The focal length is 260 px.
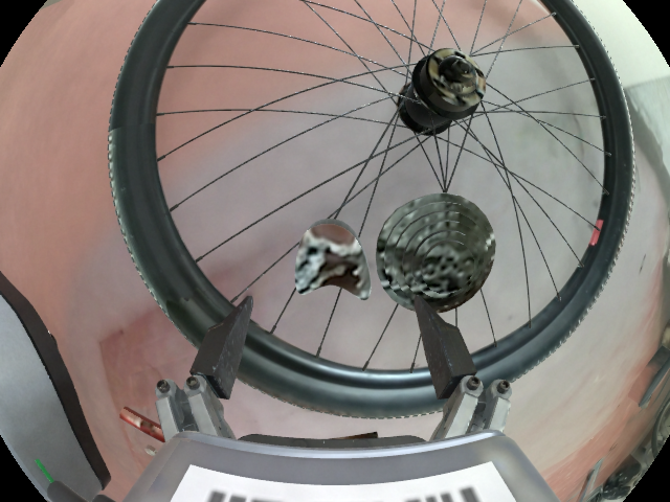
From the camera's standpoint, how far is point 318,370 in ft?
0.870

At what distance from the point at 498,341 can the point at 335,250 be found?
246 mm

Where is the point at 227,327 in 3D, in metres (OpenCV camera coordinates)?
(-0.049, 0.035, 0.111)

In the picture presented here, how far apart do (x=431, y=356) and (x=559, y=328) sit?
292mm

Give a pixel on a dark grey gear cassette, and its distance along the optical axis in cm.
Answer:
(420,231), 20.2 cm

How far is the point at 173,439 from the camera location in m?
0.019

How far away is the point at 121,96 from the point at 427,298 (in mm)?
377

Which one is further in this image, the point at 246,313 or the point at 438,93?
the point at 438,93

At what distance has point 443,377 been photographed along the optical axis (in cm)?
9.6

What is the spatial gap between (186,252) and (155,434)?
34.7cm

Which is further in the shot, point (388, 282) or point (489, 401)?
point (388, 282)

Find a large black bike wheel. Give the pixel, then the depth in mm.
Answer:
[448, 95], 162 mm

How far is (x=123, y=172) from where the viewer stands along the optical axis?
20.2 centimetres

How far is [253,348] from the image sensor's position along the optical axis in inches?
9.98

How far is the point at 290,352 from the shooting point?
0.262 metres

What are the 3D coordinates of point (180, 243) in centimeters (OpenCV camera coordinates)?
(-15.8, -0.8, 23.8)

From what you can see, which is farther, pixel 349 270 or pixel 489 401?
pixel 349 270

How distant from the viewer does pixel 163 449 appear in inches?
0.68

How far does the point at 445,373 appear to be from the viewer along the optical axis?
94mm
